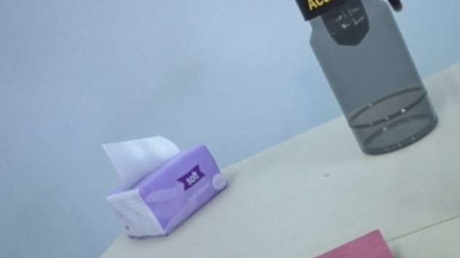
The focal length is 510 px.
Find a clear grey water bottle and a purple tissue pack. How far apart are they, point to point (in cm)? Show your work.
Clear grey water bottle: at (375, 95), depth ≈ 46.4 cm
Purple tissue pack: at (159, 182), depth ≈ 59.2 cm
Difference across the image ≈ 23.2 cm
Depth difference = 59.2 − 46.4 = 12.8 cm
Distance = √(difference across the image² + depth difference²) = √(23.2² + 12.8²) = 26.5 cm
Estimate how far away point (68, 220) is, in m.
1.382
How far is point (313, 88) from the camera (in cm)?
88.1
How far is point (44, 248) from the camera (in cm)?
149.7
